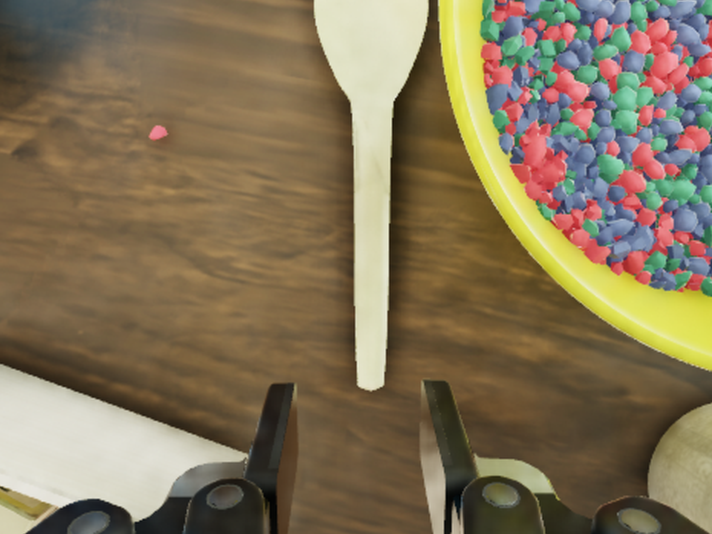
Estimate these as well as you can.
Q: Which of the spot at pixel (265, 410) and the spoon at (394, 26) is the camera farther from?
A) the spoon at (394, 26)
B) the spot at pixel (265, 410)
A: A
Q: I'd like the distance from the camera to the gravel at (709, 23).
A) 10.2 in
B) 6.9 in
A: B
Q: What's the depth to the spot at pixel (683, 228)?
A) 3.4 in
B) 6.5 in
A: B
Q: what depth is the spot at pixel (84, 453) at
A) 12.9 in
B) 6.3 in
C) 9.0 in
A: B
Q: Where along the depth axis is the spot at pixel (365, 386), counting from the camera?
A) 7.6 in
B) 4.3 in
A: A
